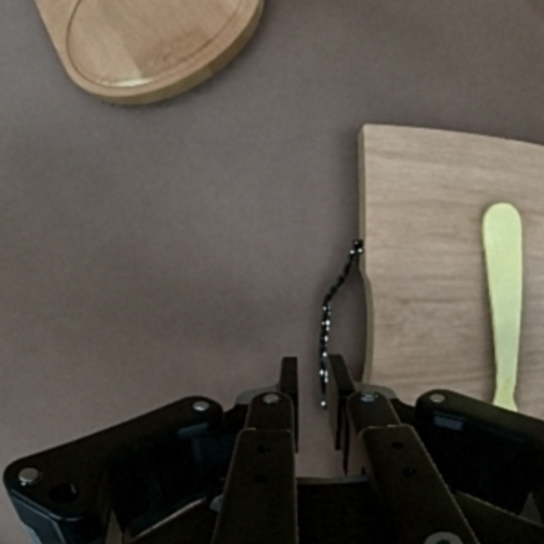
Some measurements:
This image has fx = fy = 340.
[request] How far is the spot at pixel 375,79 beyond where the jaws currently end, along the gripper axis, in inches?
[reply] 1.7
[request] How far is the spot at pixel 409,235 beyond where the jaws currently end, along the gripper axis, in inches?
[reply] 1.0
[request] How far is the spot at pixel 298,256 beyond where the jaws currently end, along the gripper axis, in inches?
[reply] 1.7
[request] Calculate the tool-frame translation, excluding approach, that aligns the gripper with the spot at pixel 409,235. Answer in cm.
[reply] right: 4.7 and up: 5.8
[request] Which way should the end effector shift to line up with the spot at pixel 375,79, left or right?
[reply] right
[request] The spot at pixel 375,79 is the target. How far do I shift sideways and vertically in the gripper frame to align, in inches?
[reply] right: 1.5 and up: 5.7
